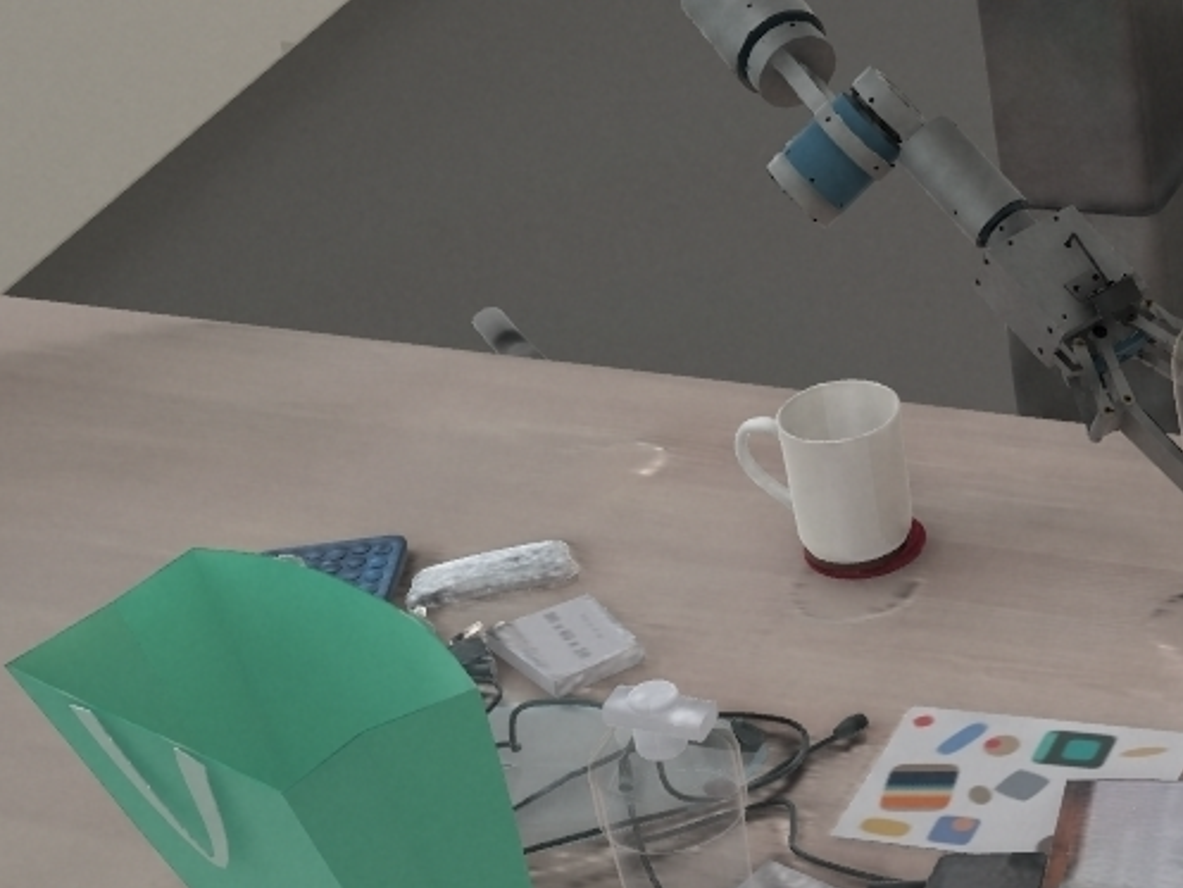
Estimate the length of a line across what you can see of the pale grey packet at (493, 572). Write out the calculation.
Real size: about 11.6 cm
Edge pixels: (409, 590), (570, 557)
Apparent size = sqrt((570 - 409)^2 + (590 - 557)^2) = 164 px
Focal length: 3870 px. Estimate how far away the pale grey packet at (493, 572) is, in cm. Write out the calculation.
Depth = focal length * real size / apparent size = 3870 * 11.6 / 164 = 273.7 cm
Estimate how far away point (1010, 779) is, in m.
2.486
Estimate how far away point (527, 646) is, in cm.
266.8
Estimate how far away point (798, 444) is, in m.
2.675
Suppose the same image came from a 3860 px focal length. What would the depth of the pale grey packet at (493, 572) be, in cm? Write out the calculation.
Depth = focal length * real size / apparent size = 3860 * 11.6 / 164 = 273.0 cm
